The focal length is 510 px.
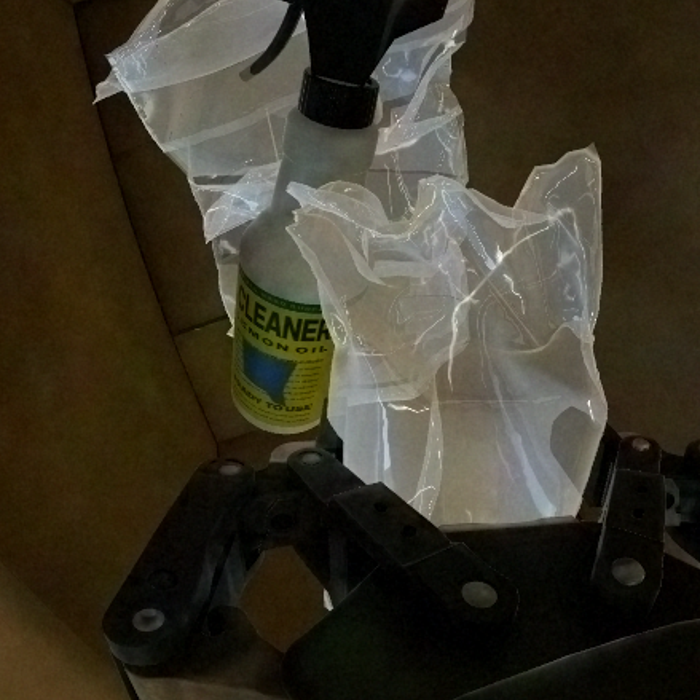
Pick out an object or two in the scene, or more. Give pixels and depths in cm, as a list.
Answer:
- clear plastic bag (442, 423): 10.5 cm

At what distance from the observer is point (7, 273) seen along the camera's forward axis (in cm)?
12.2

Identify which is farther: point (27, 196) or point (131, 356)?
point (131, 356)

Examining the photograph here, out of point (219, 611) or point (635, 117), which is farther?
point (635, 117)

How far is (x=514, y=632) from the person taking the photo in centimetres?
6.8

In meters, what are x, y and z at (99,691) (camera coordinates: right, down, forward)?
(-0.064, 0.090, 0.103)

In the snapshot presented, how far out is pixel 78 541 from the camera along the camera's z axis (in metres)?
0.123

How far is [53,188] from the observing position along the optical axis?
0.170 metres

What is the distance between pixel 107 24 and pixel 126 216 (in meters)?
0.119

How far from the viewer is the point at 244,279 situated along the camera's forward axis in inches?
9.28

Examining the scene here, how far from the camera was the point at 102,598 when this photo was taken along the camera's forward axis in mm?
124

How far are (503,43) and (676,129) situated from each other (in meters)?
0.105

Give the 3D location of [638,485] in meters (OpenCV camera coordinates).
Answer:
(0.060, 0.029, 0.093)

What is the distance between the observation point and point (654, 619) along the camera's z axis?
6.6 cm

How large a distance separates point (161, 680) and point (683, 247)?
0.178 meters

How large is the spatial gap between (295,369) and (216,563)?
0.173 m

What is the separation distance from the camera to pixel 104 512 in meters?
0.148

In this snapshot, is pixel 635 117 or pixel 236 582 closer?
pixel 236 582
